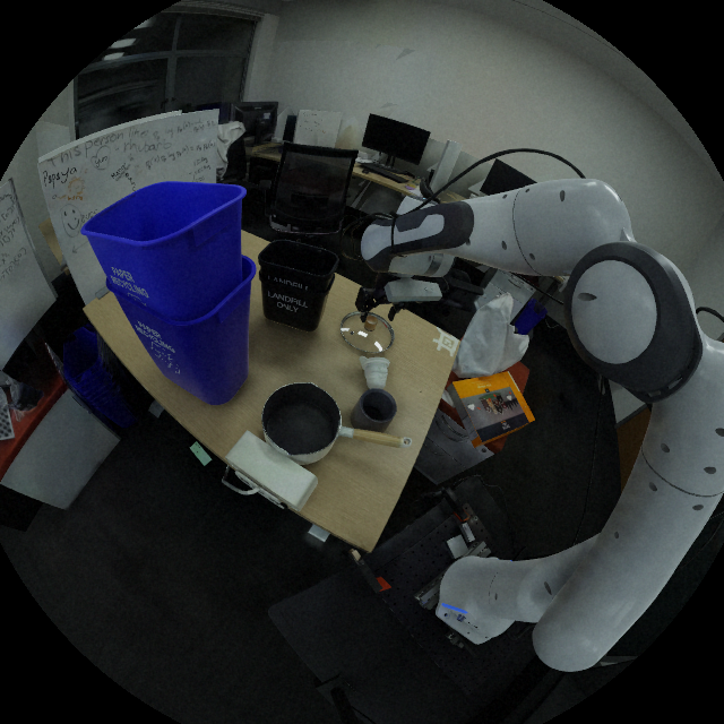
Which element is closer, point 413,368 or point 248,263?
point 248,263

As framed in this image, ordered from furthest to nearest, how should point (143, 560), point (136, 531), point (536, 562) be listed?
point (136, 531) > point (143, 560) > point (536, 562)

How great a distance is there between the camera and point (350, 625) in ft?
1.270

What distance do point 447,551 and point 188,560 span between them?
110.0cm

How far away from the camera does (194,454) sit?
44.86 inches

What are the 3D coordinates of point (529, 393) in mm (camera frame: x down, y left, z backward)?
(252, -1361, -1968)

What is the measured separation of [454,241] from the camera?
0.294 metres

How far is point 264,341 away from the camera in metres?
0.733

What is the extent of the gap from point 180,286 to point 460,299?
1.679 meters

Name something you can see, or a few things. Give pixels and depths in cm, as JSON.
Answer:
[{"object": "white plastic bag", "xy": [497, 337], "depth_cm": 97.6}, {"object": "black bin", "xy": [277, 251], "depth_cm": 69.5}, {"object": "white saucepan", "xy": [298, 427], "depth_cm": 60.9}, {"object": "blue recycling bin", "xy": [210, 352], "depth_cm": 42.5}, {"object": "white box", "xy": [248, 456], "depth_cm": 48.9}]

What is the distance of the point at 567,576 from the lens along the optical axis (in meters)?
0.230

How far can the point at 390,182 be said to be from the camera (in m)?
2.032

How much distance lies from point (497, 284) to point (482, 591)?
236.8 cm

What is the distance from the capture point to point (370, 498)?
21.75 inches

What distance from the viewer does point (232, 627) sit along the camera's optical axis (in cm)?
70.4

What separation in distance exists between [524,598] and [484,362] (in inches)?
34.04

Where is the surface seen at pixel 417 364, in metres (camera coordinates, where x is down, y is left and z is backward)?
(0.008, -0.166, -0.817)

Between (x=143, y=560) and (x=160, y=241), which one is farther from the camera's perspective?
(x=143, y=560)
